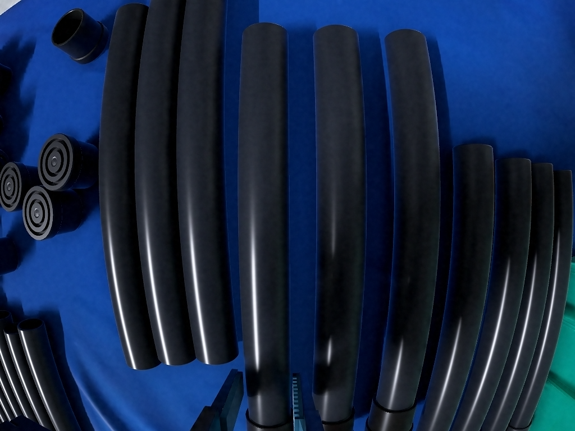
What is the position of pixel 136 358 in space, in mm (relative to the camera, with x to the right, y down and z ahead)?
(-87, 82, 133)

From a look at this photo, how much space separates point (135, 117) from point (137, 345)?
12.6 cm

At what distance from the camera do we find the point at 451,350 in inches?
5.35

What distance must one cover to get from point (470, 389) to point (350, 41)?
0.230m

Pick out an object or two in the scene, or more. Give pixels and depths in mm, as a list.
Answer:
- black tube [398, 385]: 133 mm
- black cap [72, 26]: 127 mm

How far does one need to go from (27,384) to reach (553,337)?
42.2cm

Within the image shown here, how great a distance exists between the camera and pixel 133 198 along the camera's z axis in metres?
0.135

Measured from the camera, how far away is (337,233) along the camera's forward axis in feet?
0.419

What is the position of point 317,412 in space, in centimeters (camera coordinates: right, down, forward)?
(1.2, 7.8, 9.5)

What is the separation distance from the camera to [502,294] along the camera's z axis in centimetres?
13.5

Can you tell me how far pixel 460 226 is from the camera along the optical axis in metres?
0.136

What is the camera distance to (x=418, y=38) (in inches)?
4.78

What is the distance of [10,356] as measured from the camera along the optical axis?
0.142 metres

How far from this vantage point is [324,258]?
132mm

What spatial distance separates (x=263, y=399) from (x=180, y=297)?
0.070m
